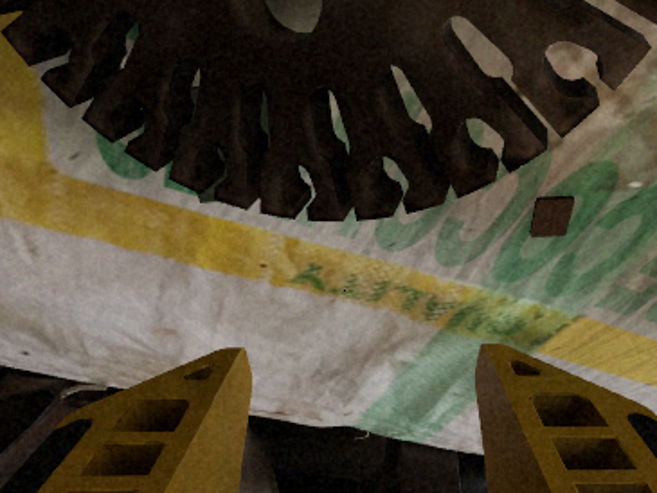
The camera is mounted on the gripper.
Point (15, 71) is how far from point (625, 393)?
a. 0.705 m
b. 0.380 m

b

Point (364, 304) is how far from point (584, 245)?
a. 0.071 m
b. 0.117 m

b

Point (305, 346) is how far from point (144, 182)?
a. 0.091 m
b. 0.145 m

b

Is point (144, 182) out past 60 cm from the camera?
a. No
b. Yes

a

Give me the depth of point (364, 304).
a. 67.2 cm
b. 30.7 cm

b

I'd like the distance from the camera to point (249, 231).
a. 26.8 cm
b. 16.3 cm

a

